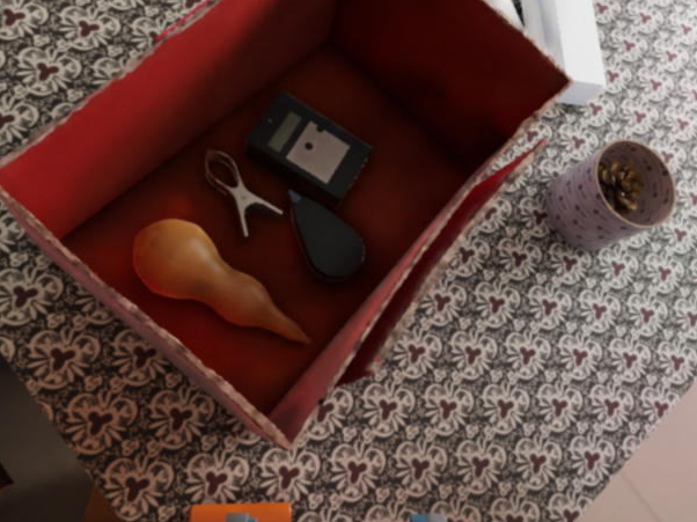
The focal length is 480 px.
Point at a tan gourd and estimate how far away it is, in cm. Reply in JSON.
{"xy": [182, 269], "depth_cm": 29.5}
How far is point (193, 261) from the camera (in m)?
0.298
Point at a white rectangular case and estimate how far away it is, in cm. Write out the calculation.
Position in the image: (565, 34)
Edges: (543, 33), (596, 24)
Span in the image = √((596 - 543)² + (33 - 24)²) = 54 px
True span ≈ 4.9 cm
Depth = focal length · true span / span in the image = 480 · 4.9 / 54 = 43.6 cm
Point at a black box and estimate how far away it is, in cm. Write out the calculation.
Position in the image: (320, 148)
Edges: (259, 119), (354, 179)
Span in the image = √((354 - 259)² + (179 - 119)²) = 112 px
True span ≈ 8.4 cm
Depth = focal length · true span / span in the image = 480 · 8.4 / 112 = 36.0 cm
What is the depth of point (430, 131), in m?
0.412
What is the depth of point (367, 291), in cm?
37.1
